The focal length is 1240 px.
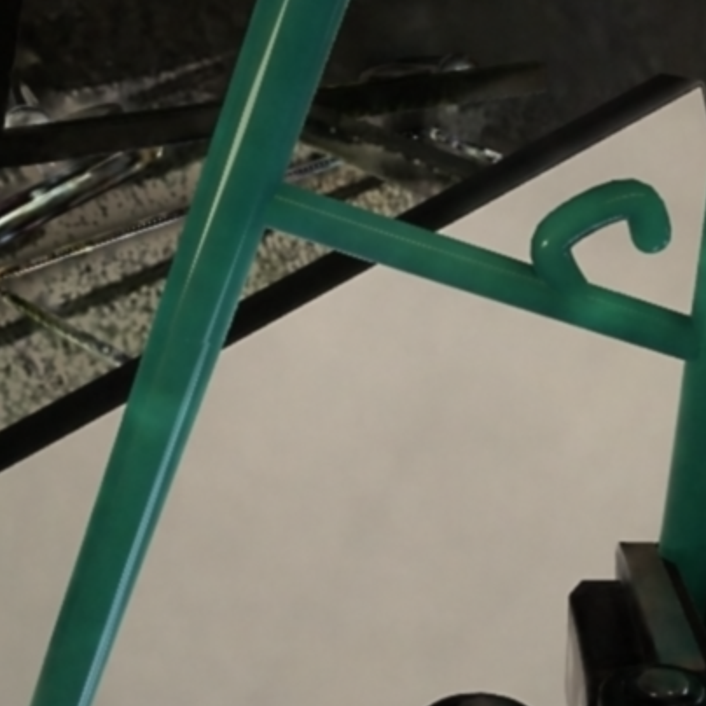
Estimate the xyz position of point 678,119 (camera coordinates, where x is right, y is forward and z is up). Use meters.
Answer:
(0.120, 0.454, 0.086)

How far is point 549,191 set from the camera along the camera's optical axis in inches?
17.35

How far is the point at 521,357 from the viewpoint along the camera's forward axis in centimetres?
45.8

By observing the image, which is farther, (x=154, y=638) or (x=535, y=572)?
(x=535, y=572)

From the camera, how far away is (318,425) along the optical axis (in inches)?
16.97

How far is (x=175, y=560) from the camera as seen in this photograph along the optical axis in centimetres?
42.4

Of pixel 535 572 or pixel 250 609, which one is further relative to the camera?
pixel 535 572

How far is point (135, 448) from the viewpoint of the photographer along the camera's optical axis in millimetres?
142

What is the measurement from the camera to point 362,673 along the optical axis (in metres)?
0.472

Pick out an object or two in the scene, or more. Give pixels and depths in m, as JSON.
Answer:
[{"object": "green coat hanger", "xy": [301, 14], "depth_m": 0.114}]

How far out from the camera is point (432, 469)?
0.456 m

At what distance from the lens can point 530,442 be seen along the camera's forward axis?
47.1 cm

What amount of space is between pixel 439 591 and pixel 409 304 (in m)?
0.118

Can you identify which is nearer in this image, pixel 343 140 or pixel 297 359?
pixel 297 359

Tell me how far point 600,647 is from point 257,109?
0.229 ft

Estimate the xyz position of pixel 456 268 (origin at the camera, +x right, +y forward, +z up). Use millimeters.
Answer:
(11, 130, 9)

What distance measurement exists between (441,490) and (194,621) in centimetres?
10.1

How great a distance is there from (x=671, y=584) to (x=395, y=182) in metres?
0.681
